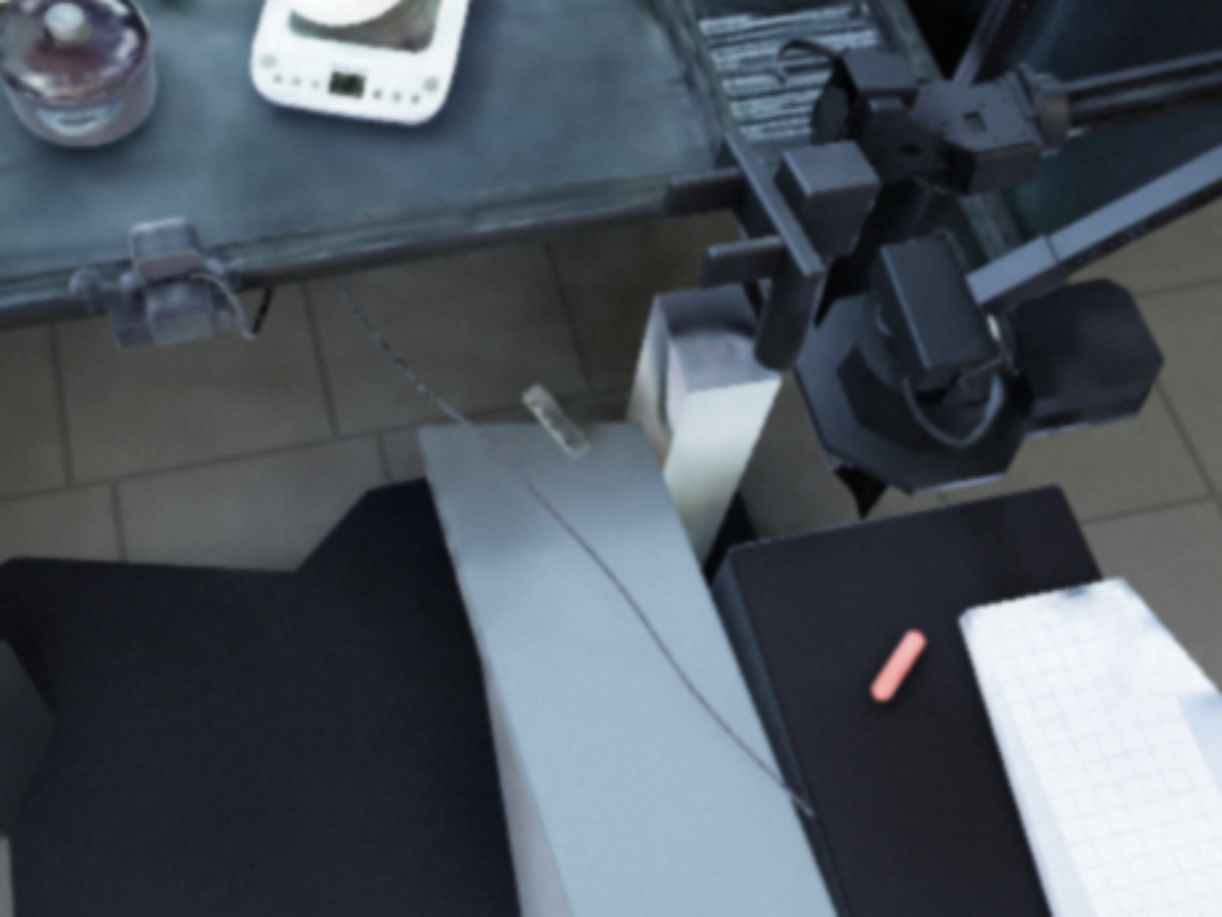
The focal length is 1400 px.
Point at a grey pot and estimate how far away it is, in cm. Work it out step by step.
Position in the image: (104, 118)
Edges: (16, 113), (156, 87)
Size in the image = √((156 - 16)² + (113 - 87)²) = 142 px
Actual size ≈ 10.5 cm
Depth = focal length · actual size / size in the image = 1400 · 10.5 / 142 = 103.5 cm
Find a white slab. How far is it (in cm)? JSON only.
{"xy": [1191, 838], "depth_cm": 107.3}
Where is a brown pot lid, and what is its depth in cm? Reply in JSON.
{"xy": [43, 35], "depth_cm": 101.7}
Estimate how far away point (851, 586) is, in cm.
118.6
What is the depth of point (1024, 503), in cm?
122.2
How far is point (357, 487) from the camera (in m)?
1.790
